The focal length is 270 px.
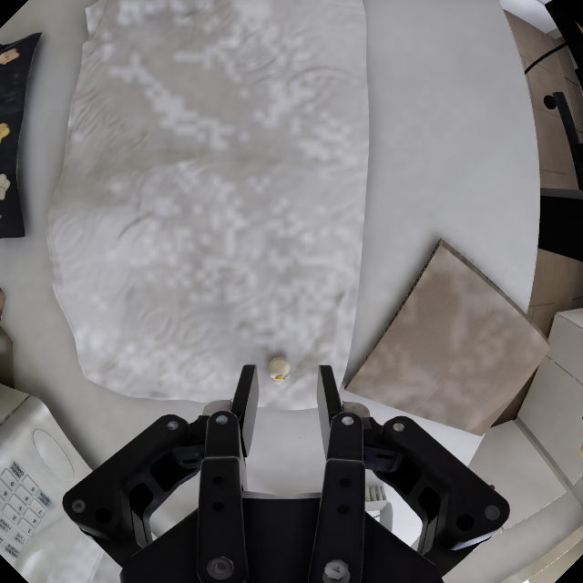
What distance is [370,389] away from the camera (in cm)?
16.0

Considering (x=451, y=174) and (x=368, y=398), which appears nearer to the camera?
(x=451, y=174)

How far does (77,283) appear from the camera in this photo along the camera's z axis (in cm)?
12.1

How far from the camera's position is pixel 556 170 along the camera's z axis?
0.741 metres

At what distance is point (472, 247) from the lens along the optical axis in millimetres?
135

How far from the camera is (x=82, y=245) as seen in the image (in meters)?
0.116

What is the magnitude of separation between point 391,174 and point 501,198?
0.256ft

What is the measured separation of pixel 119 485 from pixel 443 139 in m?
0.207

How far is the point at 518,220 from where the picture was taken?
0.128 meters

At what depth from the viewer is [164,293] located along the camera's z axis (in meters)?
0.141

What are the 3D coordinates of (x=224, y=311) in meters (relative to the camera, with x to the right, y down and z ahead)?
(-0.037, 0.011, 0.145)

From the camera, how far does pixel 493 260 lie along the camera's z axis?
0.137 metres

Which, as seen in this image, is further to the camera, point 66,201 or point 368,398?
point 368,398

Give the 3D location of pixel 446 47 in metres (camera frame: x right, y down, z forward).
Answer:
(0.094, -0.147, 0.096)

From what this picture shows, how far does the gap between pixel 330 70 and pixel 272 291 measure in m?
0.122

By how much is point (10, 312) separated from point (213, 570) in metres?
0.273
